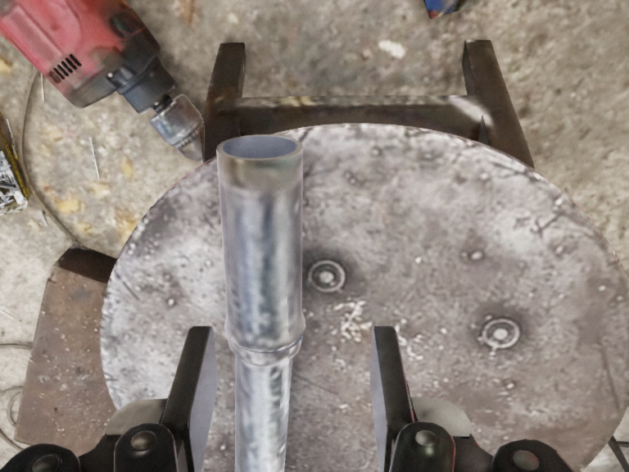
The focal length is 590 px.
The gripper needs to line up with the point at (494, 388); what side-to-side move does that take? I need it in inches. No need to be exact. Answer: right 3
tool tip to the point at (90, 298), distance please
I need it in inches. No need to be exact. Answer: 17
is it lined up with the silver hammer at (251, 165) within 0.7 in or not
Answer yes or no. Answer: no
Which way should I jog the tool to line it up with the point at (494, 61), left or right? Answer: right
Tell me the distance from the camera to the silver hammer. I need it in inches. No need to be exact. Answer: 7
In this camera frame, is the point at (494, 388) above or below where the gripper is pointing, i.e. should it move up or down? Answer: down
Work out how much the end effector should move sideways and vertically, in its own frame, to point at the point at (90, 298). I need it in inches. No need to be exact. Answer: left 8, then down 8
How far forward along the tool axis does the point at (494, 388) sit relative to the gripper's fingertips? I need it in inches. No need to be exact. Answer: 3
